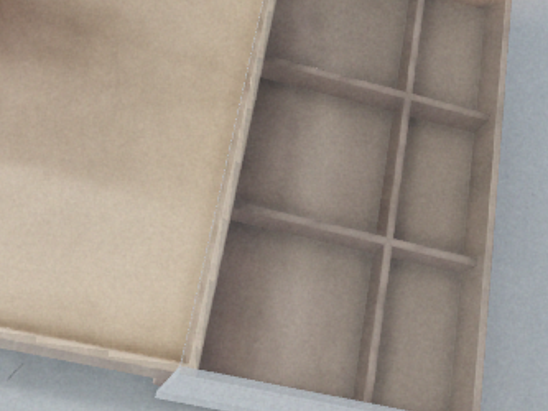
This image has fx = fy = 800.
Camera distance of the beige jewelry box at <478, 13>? Approximately 30.4 cm.
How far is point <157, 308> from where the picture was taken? Approximately 30.8 cm.
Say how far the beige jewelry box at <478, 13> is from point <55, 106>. Approximately 17.2 cm.
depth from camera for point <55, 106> Approximately 32.5 cm.
